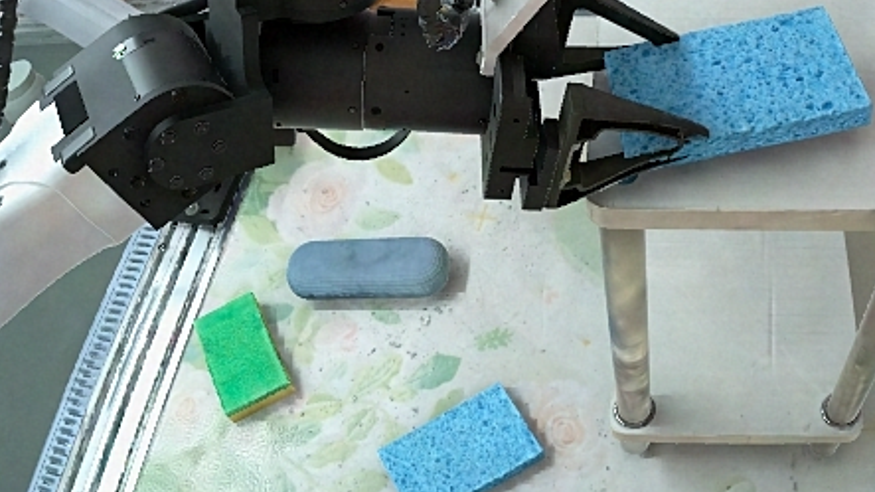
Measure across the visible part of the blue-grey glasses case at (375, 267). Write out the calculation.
Actual size ~ 15.9 cm
Edge pixels: (286, 270), (450, 266)
Apparent size = sqrt((450 - 286)**2 + (270 - 266)**2) = 164 px
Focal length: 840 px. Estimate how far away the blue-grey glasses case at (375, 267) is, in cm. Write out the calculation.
Depth = focal length * actual size / apparent size = 840 * 15.9 / 164 = 81.4 cm
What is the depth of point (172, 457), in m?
0.694
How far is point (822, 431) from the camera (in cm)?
58.1
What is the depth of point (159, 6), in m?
1.169
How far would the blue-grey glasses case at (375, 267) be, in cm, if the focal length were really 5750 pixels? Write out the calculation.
Depth = focal length * actual size / apparent size = 5750 * 15.9 / 164 = 557.5 cm
